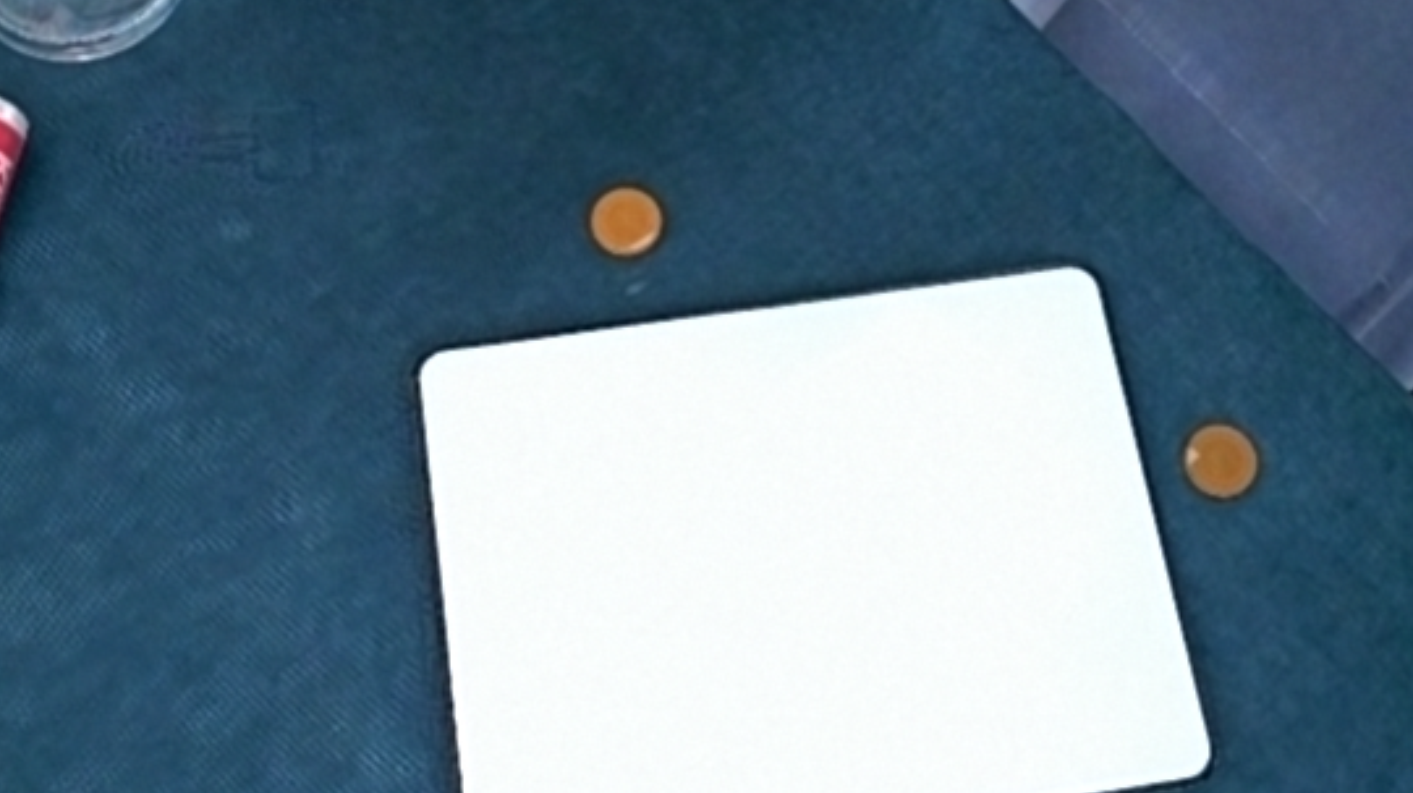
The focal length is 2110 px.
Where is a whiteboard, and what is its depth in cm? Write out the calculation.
Position in the image: (713, 529)
Endpoints: (437, 628), (1161, 514)
Span in the image = √((1161 - 437)² + (628 - 514)²) = 733 px
Real span ≈ 30.5 cm
Depth = focal length × real span / span in the image = 2110 × 30.5 / 733 = 87.8 cm
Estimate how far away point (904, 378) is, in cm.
91.1
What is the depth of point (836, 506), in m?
0.89
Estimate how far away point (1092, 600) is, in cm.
87.5
